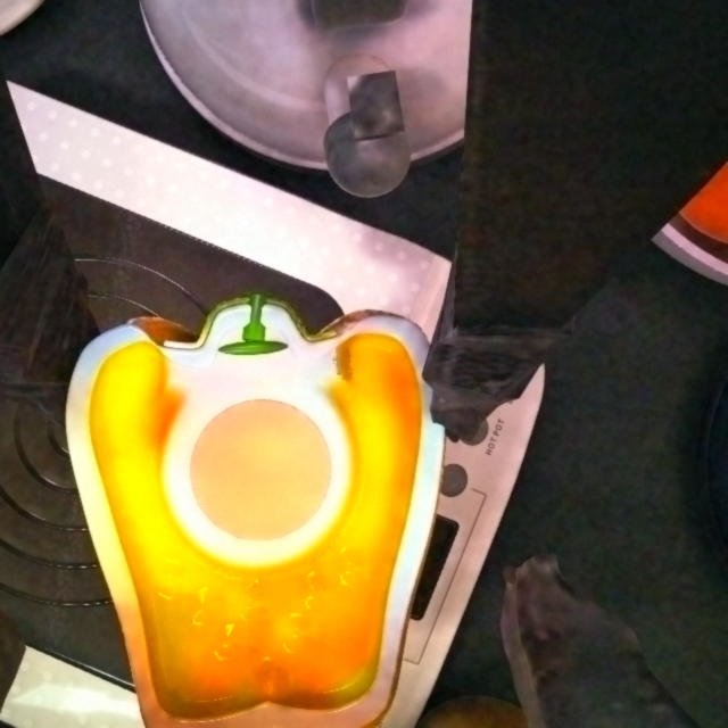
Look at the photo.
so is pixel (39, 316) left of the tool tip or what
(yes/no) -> yes
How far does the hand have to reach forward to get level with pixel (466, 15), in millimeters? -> Approximately 148 millimeters.
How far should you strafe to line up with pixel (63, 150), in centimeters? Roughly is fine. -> Probably 7 centimeters left.
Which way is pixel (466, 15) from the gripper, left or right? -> Should be right.
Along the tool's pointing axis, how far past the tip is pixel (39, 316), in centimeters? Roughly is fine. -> I'd say 2 centimeters.
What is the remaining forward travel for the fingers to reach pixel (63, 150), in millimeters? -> Close to 145 millimeters.
